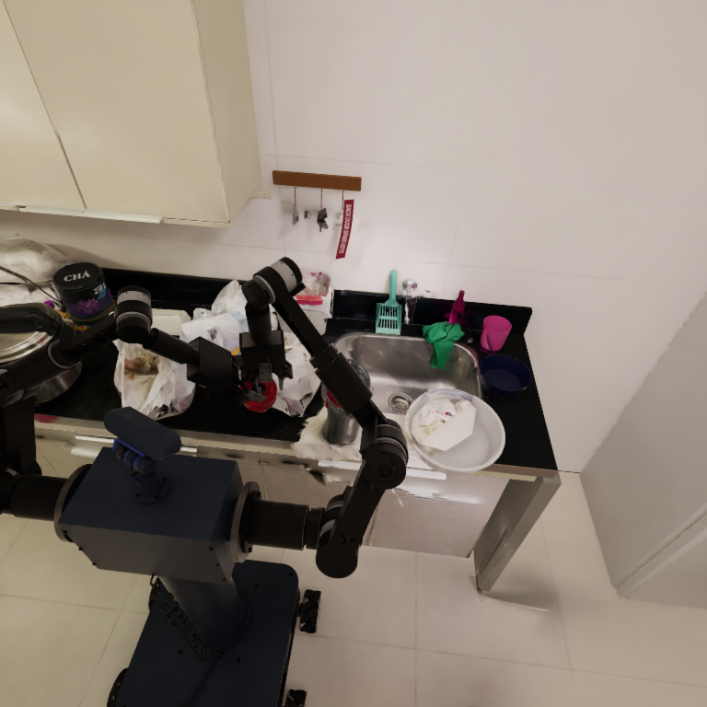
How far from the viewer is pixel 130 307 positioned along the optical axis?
842 millimetres

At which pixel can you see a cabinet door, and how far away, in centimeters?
(112,126), 100.0 centimeters

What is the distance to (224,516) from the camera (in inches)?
36.58

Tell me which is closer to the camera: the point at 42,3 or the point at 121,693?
the point at 42,3

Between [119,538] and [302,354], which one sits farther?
[302,354]

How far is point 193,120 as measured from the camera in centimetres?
97.3

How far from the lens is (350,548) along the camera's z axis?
877 mm

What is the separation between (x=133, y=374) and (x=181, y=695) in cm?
97.5

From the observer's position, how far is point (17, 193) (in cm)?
114.0

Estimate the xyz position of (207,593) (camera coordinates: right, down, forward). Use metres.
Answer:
(-0.381, 0.626, 1.172)

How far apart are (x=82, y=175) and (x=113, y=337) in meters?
0.481

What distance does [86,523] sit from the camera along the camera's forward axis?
0.872 m

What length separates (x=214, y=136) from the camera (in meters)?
0.997

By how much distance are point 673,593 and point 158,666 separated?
183.9 cm

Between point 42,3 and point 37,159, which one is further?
point 37,159

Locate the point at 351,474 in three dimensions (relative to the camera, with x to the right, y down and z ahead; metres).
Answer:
(-0.007, 0.381, 1.414)

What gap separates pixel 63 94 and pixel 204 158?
0.309 meters

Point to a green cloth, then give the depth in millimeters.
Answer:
(442,341), 1601 millimeters

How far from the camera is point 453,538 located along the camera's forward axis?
1634 millimetres
